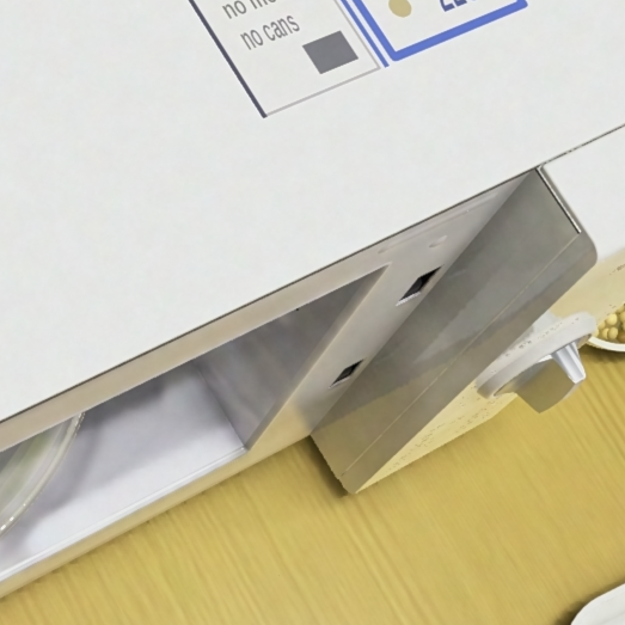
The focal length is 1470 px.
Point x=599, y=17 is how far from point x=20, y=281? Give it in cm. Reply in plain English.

The straight-line distance between point x=20, y=281 and point x=599, y=17 is 18.6cm.

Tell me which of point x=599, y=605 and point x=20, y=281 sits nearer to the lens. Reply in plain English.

Between point x=599, y=605 and point x=20, y=281, the one that comes first in depth is point x=20, y=281.

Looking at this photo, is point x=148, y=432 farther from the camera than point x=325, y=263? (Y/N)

Y

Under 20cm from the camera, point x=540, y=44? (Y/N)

N

